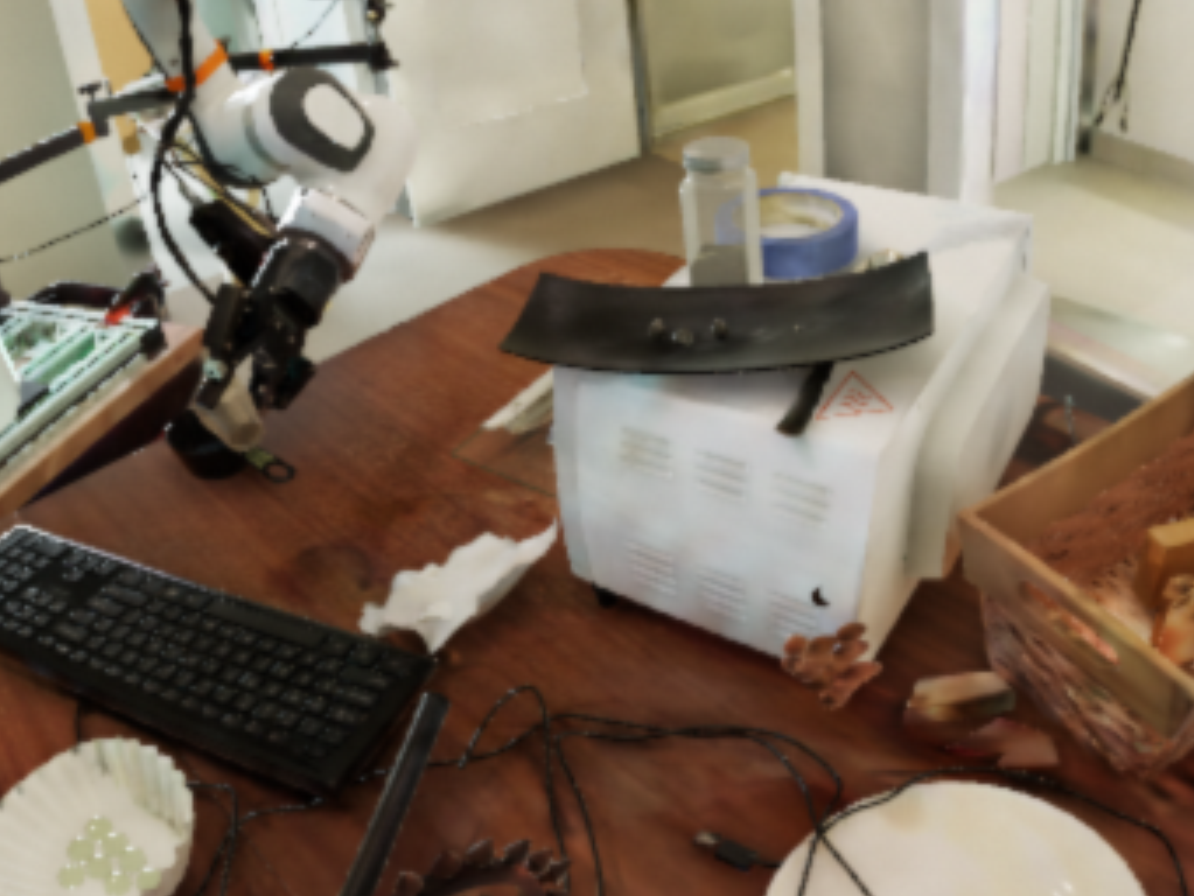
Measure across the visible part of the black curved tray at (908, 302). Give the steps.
Real span ≈ 26.1 cm
Edges: (511, 331), (934, 305)
Apparent span = √((934 − 511)² + (331 − 305)²) = 424 px
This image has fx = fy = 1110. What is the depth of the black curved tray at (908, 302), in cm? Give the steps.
Depth = focal length × real span / apparent span = 1110 × 26.1 / 424 = 68.3 cm
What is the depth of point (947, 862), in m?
0.552
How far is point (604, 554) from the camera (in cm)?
75.1
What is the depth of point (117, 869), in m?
0.636
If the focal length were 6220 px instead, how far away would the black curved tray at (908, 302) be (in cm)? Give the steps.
Depth = focal length × real span / apparent span = 6220 × 26.1 / 424 = 382.9 cm
